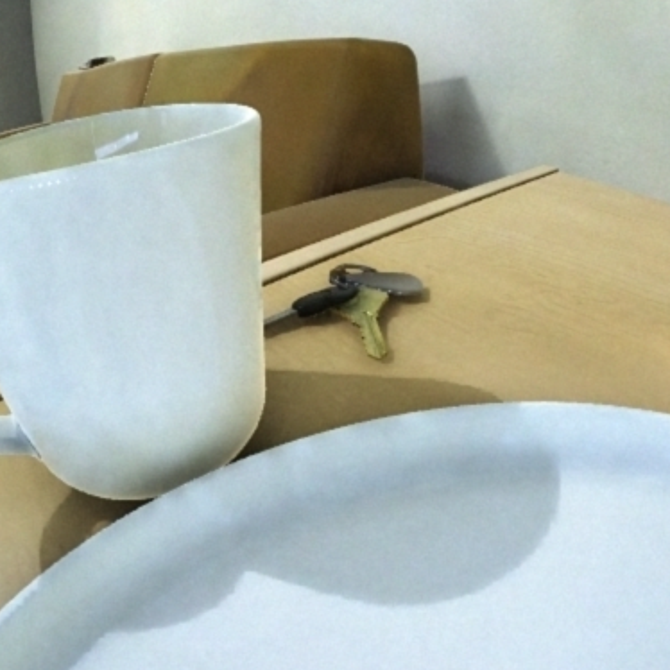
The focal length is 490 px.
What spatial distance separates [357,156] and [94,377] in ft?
1.620

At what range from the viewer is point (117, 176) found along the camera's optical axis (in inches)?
2.99

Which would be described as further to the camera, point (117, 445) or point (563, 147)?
point (563, 147)

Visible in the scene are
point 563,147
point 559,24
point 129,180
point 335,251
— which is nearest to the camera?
point 129,180

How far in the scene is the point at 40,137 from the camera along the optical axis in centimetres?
13.1

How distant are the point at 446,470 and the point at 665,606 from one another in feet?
0.238

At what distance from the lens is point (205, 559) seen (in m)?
0.112

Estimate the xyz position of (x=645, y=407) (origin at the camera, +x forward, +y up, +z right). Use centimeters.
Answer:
(16.1, -2.9, 11.8)

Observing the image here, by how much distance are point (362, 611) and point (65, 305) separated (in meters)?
0.091

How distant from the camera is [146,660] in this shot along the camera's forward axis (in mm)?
88

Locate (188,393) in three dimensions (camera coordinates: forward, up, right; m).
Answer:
(0.111, -0.014, -0.034)

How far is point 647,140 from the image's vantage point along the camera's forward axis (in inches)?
20.31

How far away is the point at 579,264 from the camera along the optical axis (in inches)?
10.46

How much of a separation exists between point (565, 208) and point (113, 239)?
1.182 feet

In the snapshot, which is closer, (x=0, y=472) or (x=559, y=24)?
(x=0, y=472)

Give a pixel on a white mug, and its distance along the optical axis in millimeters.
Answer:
(138,205), 81 millimeters

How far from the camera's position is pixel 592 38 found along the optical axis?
1.658 feet

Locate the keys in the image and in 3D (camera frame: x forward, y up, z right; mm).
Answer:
[362,301], at (220, 15, 12)

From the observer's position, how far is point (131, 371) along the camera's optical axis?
0.098 metres
